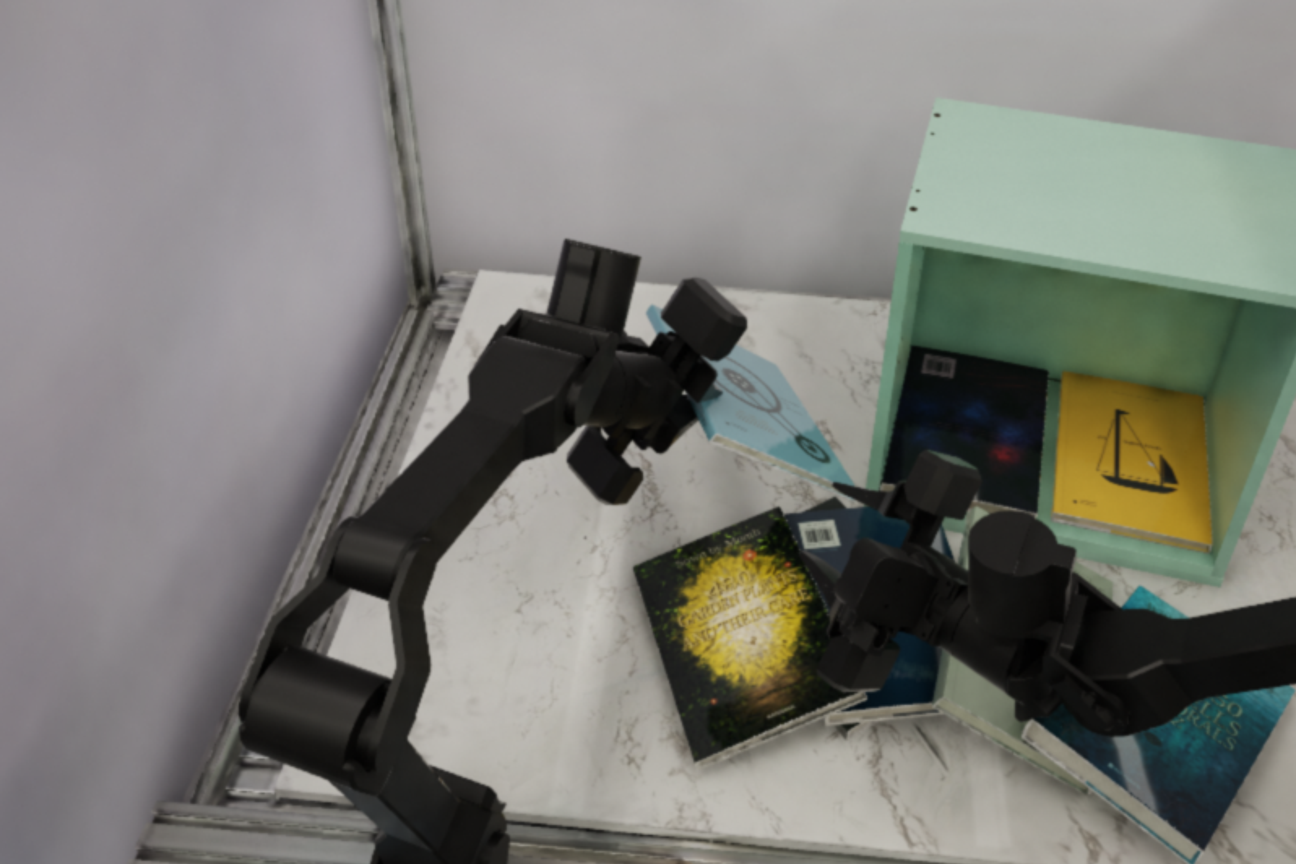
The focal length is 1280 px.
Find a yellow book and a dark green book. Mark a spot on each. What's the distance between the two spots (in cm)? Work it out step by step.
Yellow book: at (1157, 491), depth ≈ 126.6 cm
Dark green book: at (725, 634), depth ≈ 112.9 cm
Offset in the image plane ≈ 43.9 cm
Depth offset = 126.6 − 112.9 = 13.7 cm
Distance = √(offset in the image plane² + depth offset²) = √(43.9² + 13.7²) = 46.0 cm
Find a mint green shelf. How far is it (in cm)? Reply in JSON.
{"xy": [1054, 289], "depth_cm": 135.1}
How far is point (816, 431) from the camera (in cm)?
113.4
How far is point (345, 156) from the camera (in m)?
1.347
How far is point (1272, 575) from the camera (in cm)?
124.0
